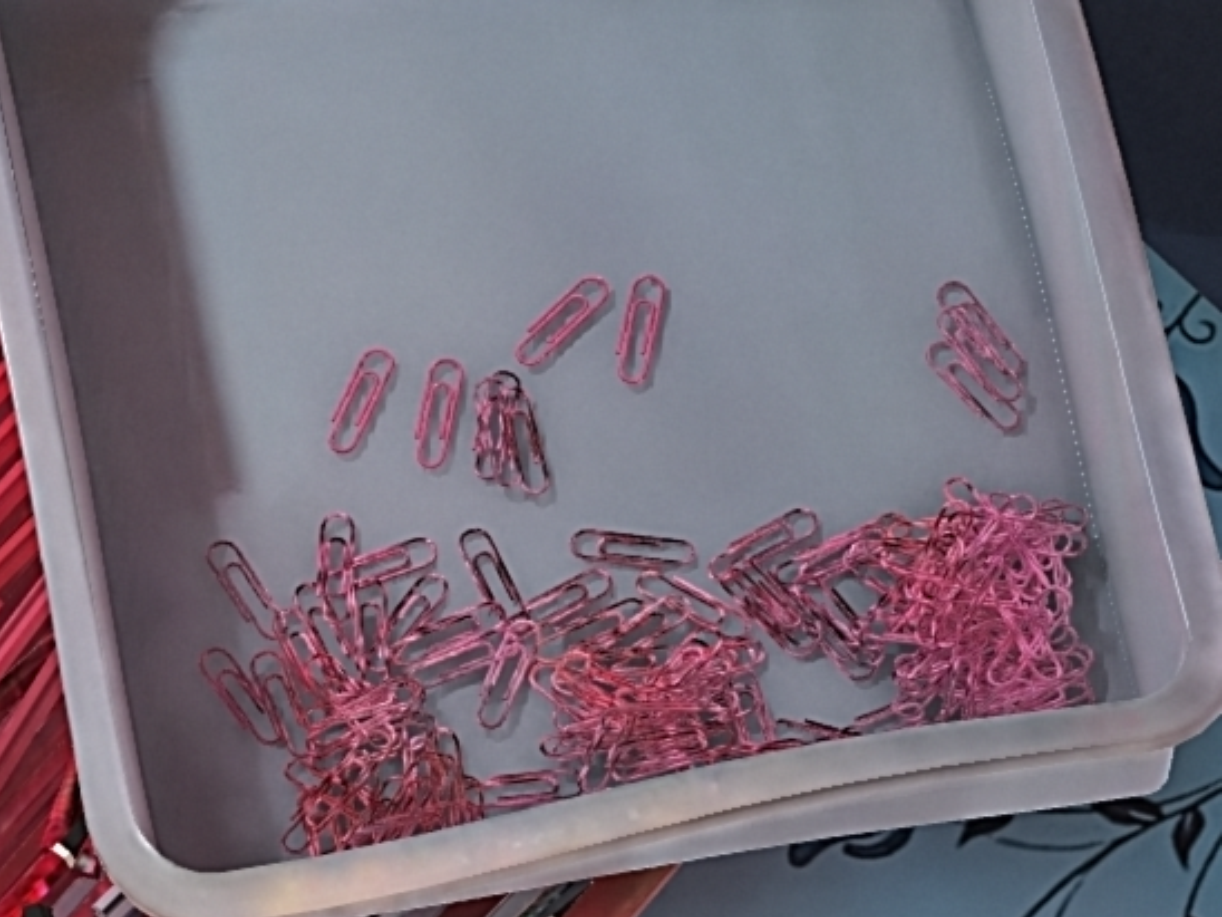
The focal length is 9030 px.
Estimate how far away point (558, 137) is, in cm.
213.5
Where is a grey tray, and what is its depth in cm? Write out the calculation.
Position in the image: (413, 170)
Endpoints: (26, 477), (1157, 301)
Size in pixels = √((1157 - 26)² + (477 - 301)²) = 1145 px
Physical size ≈ 26.0 cm
Depth = focal length · physical size / size in pixels = 9030 · 26.0 / 1145 = 205.0 cm
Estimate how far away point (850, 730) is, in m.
2.064
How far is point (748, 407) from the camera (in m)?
2.101
